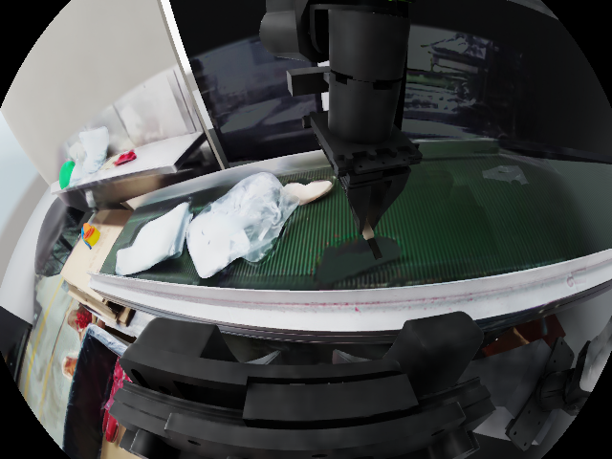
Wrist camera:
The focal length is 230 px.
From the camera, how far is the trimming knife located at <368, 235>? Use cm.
23.0
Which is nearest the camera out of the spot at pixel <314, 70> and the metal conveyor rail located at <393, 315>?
spot at pixel <314, 70>
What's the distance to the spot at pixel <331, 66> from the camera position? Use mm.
133
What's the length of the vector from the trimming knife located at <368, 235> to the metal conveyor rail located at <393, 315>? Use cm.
10.9
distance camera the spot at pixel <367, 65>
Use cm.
11.5
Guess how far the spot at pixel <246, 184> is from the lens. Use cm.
45.3
